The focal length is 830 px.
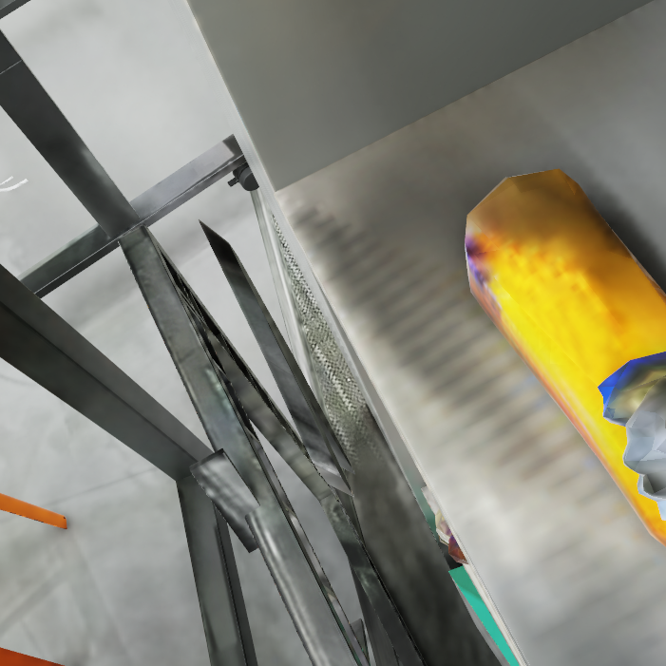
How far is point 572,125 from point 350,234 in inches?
3.28

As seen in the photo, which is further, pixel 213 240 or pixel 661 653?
pixel 213 240

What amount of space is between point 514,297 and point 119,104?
72.74 inches

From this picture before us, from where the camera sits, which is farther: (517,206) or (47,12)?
(47,12)

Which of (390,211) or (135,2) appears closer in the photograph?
(390,211)

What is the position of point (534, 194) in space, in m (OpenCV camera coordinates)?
(0.057, -0.039, 0.233)

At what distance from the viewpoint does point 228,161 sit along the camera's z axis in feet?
5.062

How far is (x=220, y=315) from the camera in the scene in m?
1.594

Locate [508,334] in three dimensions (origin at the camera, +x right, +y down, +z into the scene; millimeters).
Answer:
(52, 1, 243)

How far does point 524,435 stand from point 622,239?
2.79 inches

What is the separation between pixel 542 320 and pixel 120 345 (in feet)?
4.821

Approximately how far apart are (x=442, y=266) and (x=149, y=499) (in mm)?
1282

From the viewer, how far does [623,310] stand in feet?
0.713

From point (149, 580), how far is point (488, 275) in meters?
1.281

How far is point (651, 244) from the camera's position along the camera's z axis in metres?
0.252

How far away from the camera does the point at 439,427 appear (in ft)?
0.790

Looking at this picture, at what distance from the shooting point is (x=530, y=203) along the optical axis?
23.1cm

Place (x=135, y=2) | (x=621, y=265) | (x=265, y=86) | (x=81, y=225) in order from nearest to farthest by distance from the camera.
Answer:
(x=621, y=265)
(x=265, y=86)
(x=81, y=225)
(x=135, y=2)

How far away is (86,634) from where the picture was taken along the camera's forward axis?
1.370m

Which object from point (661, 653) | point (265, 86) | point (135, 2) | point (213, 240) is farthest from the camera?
point (135, 2)

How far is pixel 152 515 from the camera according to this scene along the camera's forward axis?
144.0cm

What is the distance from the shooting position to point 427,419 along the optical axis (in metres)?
0.243

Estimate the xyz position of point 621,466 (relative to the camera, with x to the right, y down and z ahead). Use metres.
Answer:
(0.074, 0.034, 0.211)
